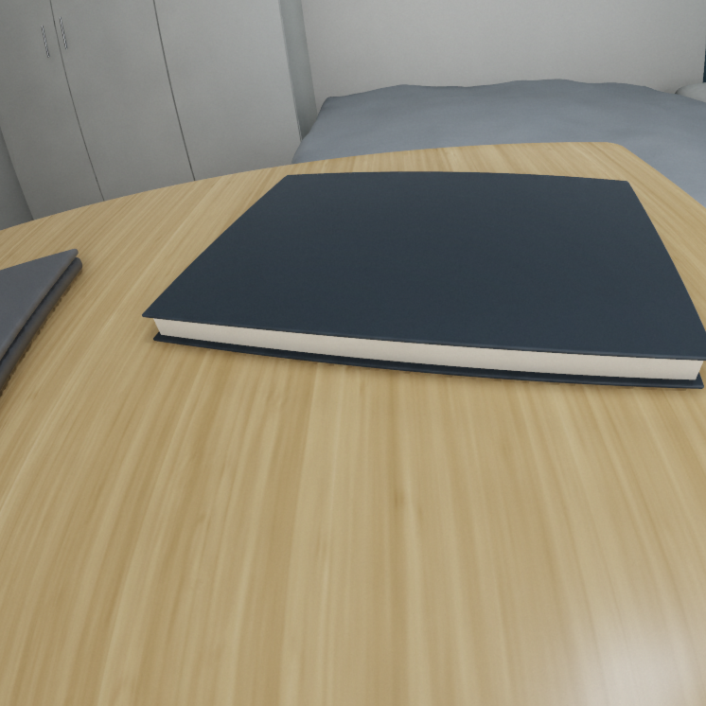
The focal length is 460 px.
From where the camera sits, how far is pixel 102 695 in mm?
80

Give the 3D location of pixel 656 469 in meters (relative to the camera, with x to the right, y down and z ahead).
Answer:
(0.082, 0.035, 0.103)

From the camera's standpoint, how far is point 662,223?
19.7cm

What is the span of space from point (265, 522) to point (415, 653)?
51 millimetres

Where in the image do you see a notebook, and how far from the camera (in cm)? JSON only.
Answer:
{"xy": [542, 297], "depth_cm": 14.4}

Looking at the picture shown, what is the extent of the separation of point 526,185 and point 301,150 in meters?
1.017

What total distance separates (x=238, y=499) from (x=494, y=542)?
6.9 cm

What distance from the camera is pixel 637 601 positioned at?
0.080 meters

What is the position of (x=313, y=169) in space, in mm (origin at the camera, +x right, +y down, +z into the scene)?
(-31, -135, 319)

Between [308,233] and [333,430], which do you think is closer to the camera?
[333,430]

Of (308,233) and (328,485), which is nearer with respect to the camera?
(328,485)

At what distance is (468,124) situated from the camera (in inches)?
41.09

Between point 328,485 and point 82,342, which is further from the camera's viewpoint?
point 82,342

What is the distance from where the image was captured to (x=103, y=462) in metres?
0.137

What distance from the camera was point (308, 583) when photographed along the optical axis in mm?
101

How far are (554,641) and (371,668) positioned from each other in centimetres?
4.0

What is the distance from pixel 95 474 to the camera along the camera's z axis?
0.133 m

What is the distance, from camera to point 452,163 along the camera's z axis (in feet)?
0.961
